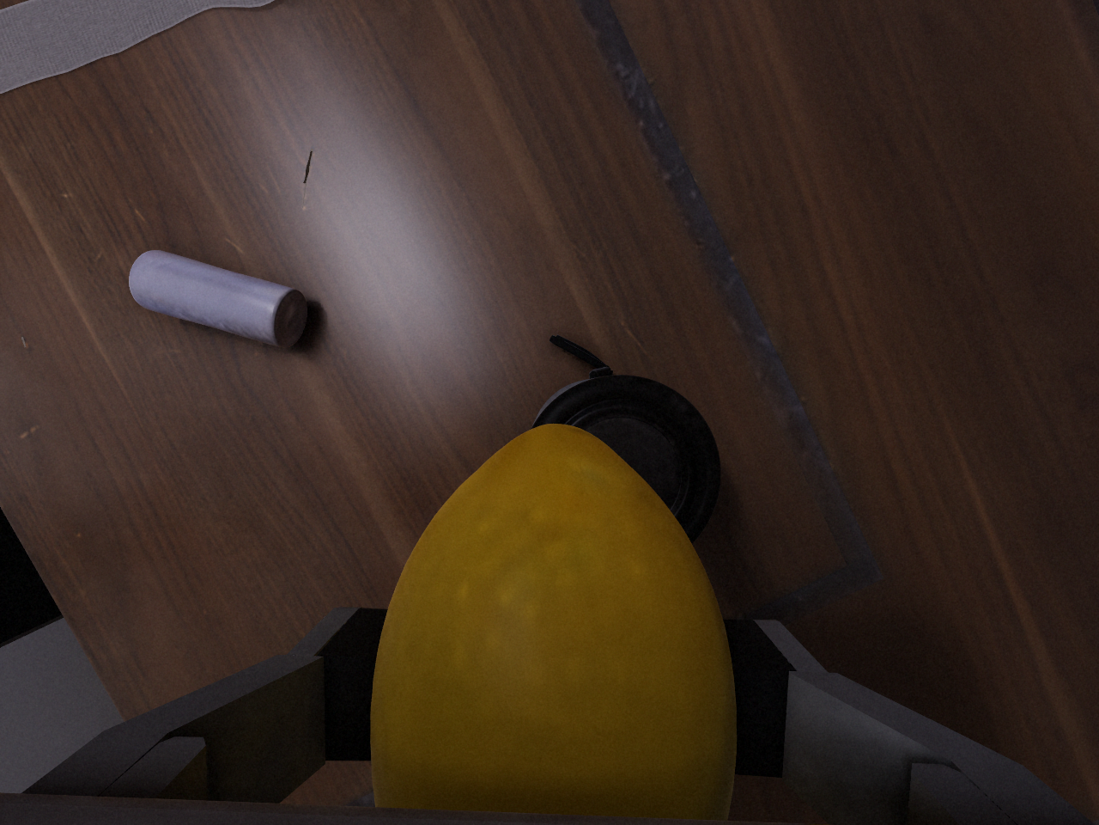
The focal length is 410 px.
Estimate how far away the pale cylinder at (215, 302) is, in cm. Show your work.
Actual span ≈ 3.3 cm
Edge pixels: (209, 326), (225, 270)
Span in pixels = √((225 - 209)² + (326 - 270)²) = 58 px
Depth = focal length · actual span / span in pixels = 410 · 3.3 / 58 = 23.3 cm
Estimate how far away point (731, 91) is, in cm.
24.8
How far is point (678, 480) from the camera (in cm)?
16.5
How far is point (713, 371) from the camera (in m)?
0.259
